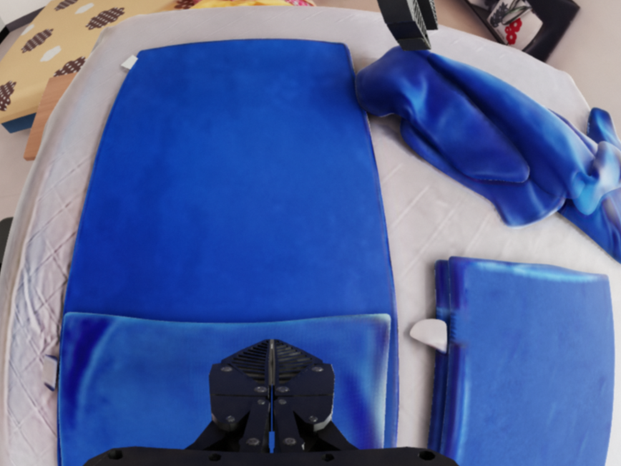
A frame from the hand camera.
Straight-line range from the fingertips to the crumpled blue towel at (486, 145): 0.30 meters.
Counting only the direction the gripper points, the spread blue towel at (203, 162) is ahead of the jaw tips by 0.11 meters.
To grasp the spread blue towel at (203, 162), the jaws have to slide left.
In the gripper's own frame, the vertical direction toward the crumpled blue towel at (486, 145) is up.
